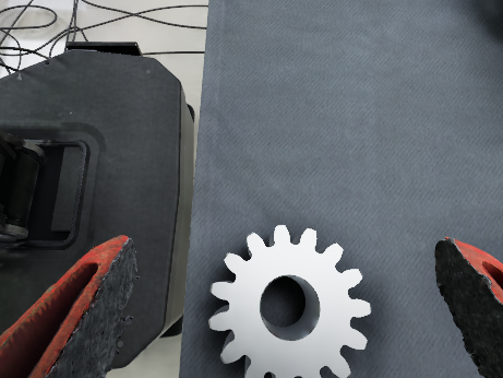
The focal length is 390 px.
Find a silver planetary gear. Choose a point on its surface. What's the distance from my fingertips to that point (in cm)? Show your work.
Where the fingertips would meet: pixel (283, 255), depth ≈ 9.7 cm
Silver planetary gear: pixel (260, 350), depth ≈ 9.8 cm
Ahead = object depth - fingertip depth = 9.8 - 9.7 = 0.1 cm
Right of the fingertips ≈ -0.6 cm
Down from the fingertips ≈ 2.4 cm
Distance = √(ahead² + right² + down²) = √(0.1² + (-0.6)² + 2.4²) = 2.5 cm
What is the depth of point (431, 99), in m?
0.149
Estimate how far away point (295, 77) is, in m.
0.152
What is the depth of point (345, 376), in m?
0.096
